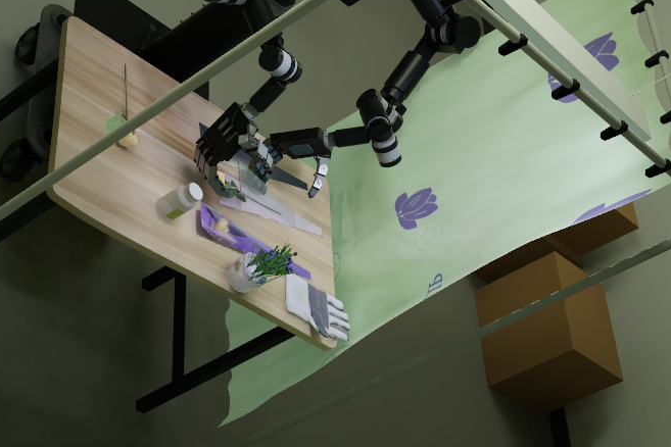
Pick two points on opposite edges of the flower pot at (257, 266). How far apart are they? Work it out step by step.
True size ≈ 17.9 cm
Edge pixels: (227, 278), (289, 253)
Size in the image = sqrt((289 - 227)^2 + (278 - 253)^2) = 67 px
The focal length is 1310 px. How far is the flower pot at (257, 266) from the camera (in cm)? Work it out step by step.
Depth = focal length * true size / size in the image = 1310 * 17.9 / 67 = 350.0 cm
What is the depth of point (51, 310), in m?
3.923
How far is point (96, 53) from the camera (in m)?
3.415
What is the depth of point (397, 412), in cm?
510.1
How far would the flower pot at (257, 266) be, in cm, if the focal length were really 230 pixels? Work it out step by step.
Depth = focal length * true size / size in the image = 230 * 17.9 / 67 = 61.4 cm
